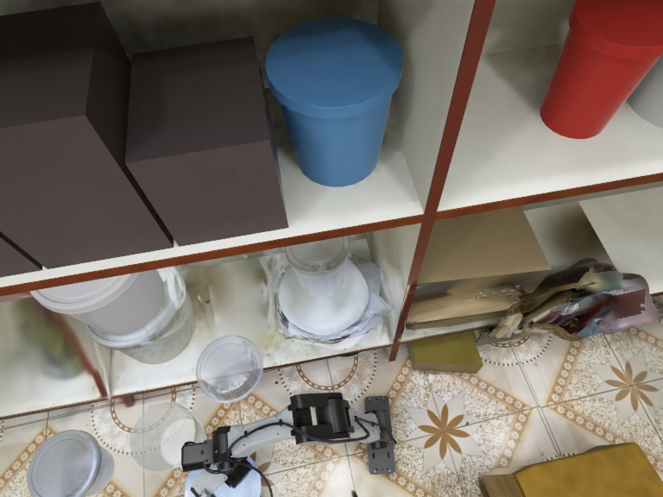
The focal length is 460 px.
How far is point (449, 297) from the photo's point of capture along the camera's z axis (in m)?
1.035

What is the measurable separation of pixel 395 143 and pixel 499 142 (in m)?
0.174

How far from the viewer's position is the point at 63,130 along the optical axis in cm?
47.2

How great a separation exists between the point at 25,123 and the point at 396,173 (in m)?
0.504

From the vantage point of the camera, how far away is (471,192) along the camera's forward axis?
2.362 ft

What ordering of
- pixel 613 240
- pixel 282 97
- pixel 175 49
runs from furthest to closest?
pixel 613 240 → pixel 175 49 → pixel 282 97

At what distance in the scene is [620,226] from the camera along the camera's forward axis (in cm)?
138.6

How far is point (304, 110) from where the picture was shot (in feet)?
1.892

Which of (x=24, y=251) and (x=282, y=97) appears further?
(x=24, y=251)

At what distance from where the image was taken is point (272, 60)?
0.611 metres

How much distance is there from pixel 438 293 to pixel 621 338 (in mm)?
767

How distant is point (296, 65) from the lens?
60.0 cm

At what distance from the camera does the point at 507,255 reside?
1.007m

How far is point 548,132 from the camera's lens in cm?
77.7

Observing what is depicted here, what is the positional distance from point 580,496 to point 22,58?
120.1 centimetres

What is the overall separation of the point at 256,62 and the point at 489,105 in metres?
0.434

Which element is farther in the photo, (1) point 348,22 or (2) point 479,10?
(1) point 348,22

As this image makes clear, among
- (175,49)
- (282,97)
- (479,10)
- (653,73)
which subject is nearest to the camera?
(479,10)

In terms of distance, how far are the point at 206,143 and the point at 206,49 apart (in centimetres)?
17.5

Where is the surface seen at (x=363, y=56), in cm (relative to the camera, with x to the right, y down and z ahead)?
(4.2, -25.3, 60.1)

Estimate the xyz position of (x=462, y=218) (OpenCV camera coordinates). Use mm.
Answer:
(300, -68, 1047)

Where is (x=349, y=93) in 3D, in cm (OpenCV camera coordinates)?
(2.2, -19.4, 57.2)

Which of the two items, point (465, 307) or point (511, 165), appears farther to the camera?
point (465, 307)
